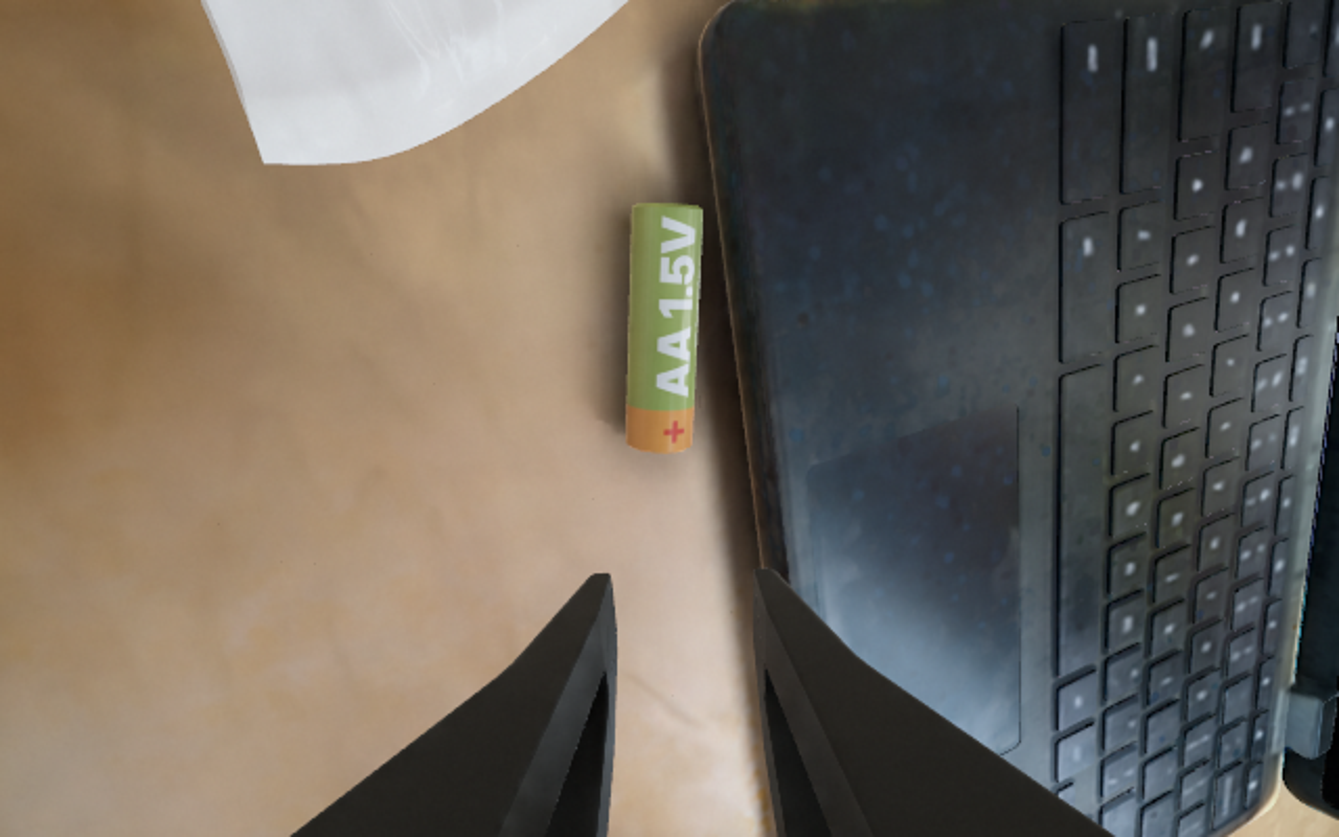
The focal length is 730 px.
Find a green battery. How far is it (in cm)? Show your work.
Position in the image: (676, 289)
Edge pixels: (656, 453), (668, 203)
Apparent size = sqrt((668 - 656)^2 + (453 - 203)^2) = 250 px
True size: about 5.0 cm
Distance = focal length * true size / apparent size = 730 * 5.0 / 250 = 14.6 cm
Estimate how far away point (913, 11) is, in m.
0.150
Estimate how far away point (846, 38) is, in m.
0.146
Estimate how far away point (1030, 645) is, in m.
0.209
